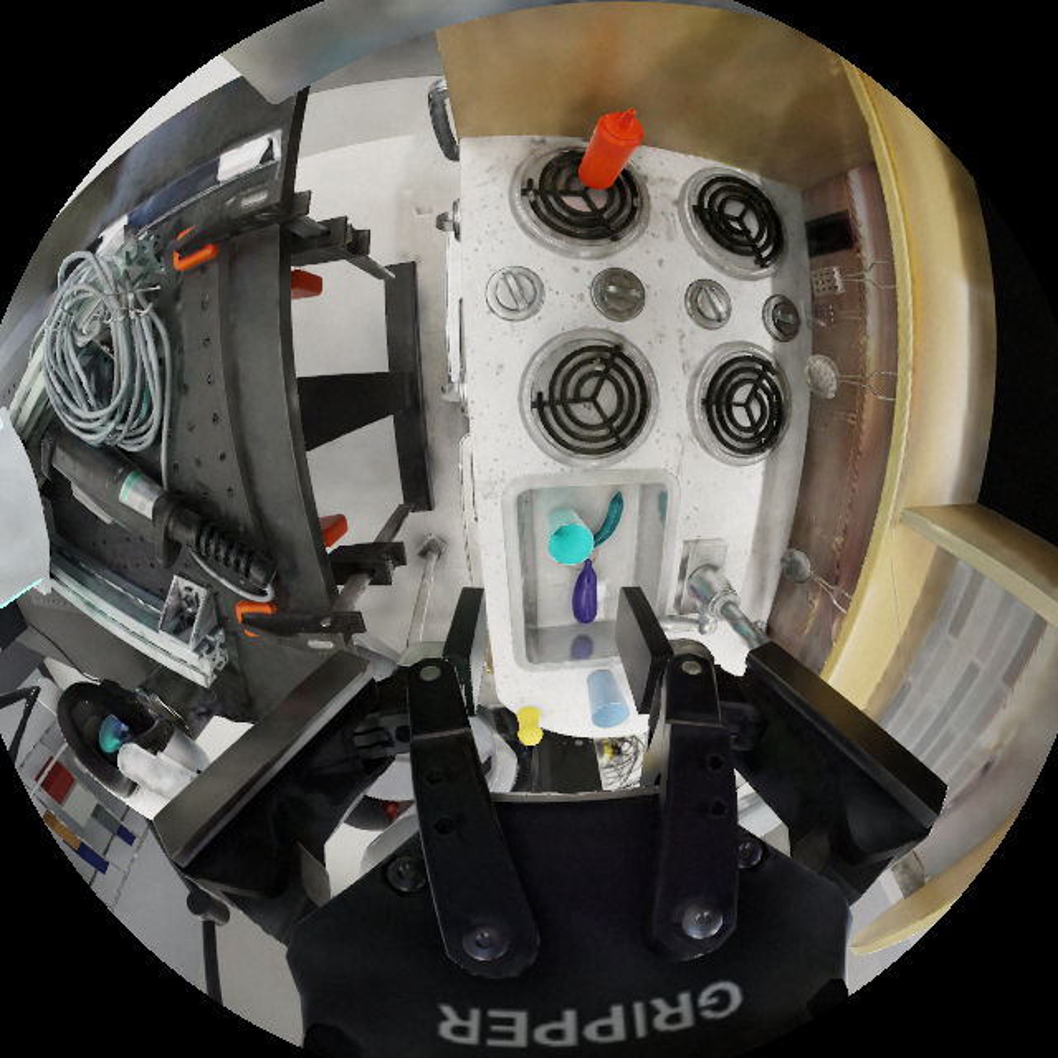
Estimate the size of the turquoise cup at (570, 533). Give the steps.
Real size ≈ 6.6 cm
Edge pixels: (570, 507), (570, 564)
Apparent size = 564 - 507 = 57 px
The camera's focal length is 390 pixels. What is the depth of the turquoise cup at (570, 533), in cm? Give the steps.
Distance = focal length * real size / apparent size = 390 * 6.6 / 57 = 45.2 cm
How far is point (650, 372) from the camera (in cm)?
33.0
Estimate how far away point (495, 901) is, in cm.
3.2
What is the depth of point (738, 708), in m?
0.072
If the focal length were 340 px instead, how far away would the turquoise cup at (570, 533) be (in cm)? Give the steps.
Distance = focal length * real size / apparent size = 340 * 6.6 / 57 = 39.4 cm
